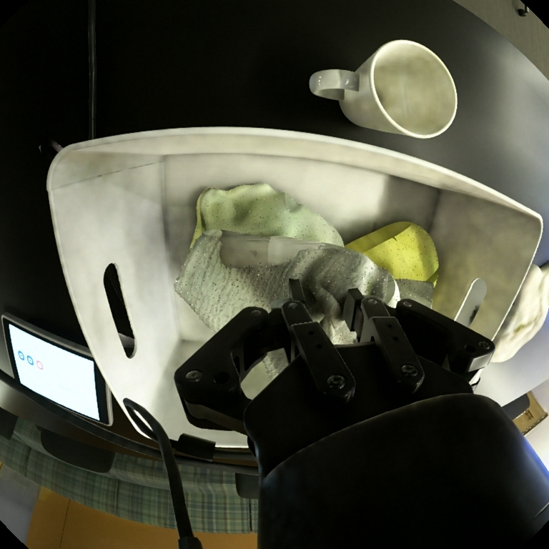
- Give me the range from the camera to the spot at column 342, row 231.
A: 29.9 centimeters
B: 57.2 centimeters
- A
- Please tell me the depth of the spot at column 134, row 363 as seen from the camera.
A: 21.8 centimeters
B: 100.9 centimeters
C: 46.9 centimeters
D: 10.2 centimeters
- A
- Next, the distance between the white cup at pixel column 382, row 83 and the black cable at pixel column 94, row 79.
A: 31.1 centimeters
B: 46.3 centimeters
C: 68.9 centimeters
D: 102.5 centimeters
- A
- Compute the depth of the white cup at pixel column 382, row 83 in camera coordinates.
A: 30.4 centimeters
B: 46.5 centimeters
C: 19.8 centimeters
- C
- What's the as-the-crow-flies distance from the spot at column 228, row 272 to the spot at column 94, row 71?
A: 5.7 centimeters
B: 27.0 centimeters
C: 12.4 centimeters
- B
